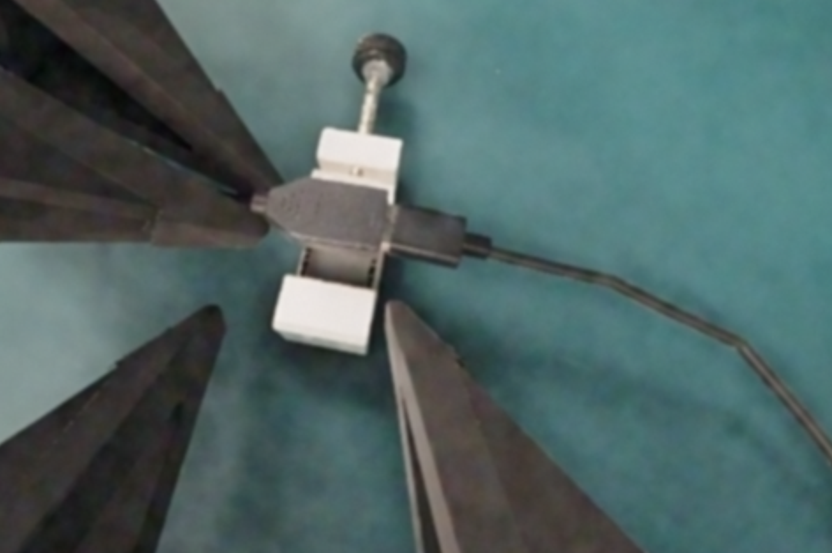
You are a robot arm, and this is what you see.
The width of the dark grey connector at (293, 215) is 1.8 cm.
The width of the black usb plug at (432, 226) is 1.4 cm.
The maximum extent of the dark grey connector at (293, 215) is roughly 3.4 cm.
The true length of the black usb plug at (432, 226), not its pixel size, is 2.7 cm.
